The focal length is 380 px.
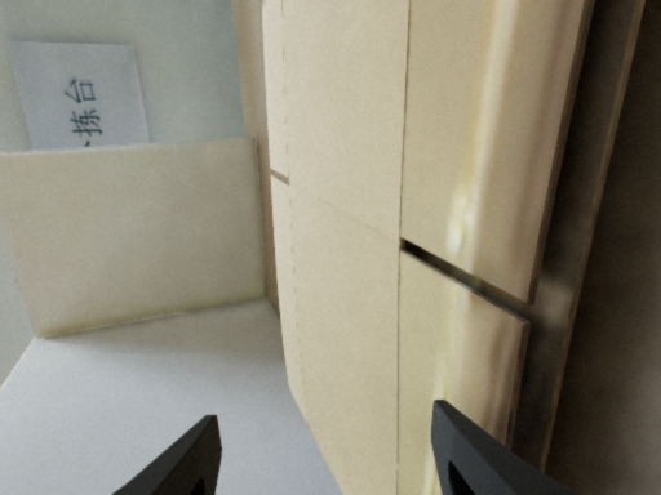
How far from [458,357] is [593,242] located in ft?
0.215

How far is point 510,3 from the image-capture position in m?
0.080

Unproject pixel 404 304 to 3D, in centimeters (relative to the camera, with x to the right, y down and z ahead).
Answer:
(2.7, 2.1, 14.1)

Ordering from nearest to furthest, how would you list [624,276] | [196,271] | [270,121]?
[624,276] < [270,121] < [196,271]

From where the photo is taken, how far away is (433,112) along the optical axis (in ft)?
0.354

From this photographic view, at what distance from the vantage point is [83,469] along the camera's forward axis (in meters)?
0.390

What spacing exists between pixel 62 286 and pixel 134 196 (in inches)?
7.65

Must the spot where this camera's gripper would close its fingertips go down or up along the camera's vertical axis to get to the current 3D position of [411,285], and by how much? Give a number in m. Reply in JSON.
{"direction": "up", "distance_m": 0.036}

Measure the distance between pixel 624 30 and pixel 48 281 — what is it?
2.497 feet

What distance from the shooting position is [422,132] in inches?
4.46

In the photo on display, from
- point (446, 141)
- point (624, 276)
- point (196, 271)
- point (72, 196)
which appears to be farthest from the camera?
point (196, 271)

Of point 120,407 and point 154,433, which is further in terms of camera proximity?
point 120,407

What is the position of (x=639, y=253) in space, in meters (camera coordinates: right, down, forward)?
(0.097, 0.002, 0.121)

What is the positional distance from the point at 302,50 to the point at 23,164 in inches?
22.04

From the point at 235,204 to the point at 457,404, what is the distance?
61.7cm

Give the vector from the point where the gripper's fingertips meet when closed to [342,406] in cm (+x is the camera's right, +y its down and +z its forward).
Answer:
(0.9, 4.7, 12.4)

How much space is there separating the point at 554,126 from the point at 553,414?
83 millimetres

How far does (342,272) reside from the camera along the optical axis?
191mm

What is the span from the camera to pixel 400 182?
0.128 metres

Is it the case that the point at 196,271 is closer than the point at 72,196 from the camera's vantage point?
No

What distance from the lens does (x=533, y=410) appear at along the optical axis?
0.117m

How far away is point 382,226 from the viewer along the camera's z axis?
14.5cm

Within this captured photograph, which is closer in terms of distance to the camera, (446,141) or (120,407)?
(446,141)

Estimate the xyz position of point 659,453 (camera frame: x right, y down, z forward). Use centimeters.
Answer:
(10.6, 6.7, 12.4)

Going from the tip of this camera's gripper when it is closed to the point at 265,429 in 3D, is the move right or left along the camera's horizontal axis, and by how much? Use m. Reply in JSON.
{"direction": "left", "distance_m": 0.073}

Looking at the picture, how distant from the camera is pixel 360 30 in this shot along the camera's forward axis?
0.137 m

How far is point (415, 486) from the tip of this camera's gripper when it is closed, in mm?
87
